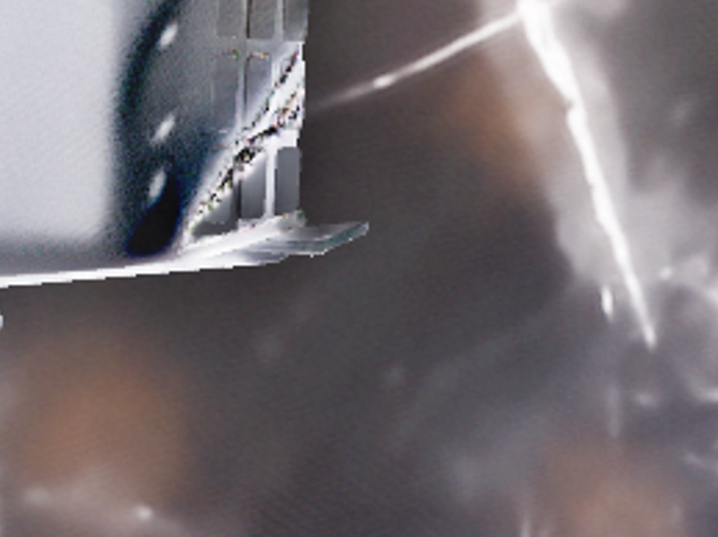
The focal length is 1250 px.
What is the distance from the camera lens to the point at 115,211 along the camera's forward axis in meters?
0.24

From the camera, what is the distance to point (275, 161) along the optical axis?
0.896 feet

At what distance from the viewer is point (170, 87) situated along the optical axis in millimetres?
244

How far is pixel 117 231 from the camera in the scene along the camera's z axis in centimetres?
23.8

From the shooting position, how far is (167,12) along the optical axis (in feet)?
0.79

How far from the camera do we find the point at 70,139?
22.8cm

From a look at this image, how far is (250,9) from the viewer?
0.26 metres

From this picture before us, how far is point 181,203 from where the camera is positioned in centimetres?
25.2

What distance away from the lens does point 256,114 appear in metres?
0.27
